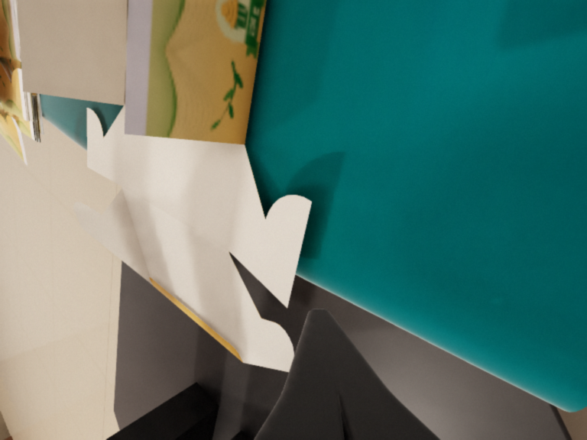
Question: Verify: the partly folded box at [162, 129] has smaller depth from the camera than the flat yellow packaging at [13, 135]. Yes or no?
Answer: Yes

Question: Which one's further back, the spot at pixel [27, 61] or the spot at pixel [318, 0]? Tell me briefly.
Answer: the spot at pixel [27, 61]

Question: Which is nearer in depth, the spot at pixel [394, 186] or the spot at pixel [247, 145]? Tell me briefly.
Answer: The spot at pixel [394, 186] is nearer.

Question: Of the two, the spot at pixel [292, 282] and the spot at pixel [160, 378], which is closest to the camera? Tell me briefly.
Answer: It looks like the spot at pixel [292, 282] is nearer.

Question: From this vantage point, how far off is the spot at pixel [102, 436]? [cm] Tell me briefly.
Answer: It's about 147.3 cm away.

